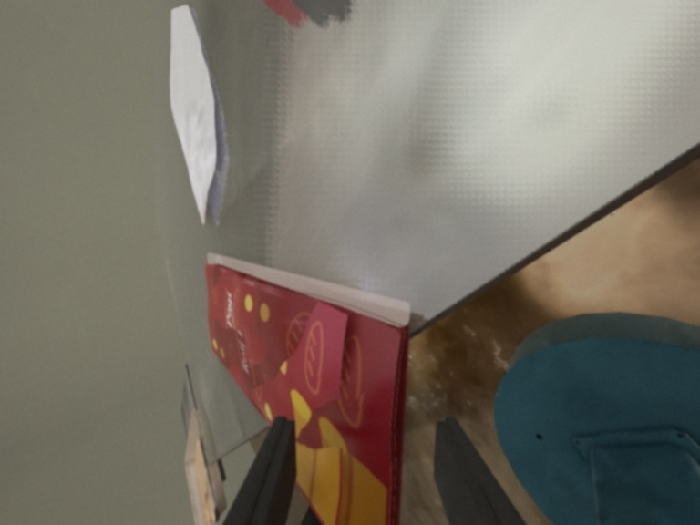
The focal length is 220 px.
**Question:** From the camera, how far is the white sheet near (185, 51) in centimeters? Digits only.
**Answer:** 27.2

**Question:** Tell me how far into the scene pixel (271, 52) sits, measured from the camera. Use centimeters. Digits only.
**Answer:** 13.7

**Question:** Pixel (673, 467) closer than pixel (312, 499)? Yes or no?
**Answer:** no

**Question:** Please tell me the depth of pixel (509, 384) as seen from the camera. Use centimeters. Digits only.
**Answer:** 59.6

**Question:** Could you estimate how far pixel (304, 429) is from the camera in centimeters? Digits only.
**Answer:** 12.0

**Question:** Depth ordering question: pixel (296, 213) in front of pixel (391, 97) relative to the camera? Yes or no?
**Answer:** no

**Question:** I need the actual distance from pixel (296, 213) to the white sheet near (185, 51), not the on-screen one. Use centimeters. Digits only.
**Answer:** 32.1

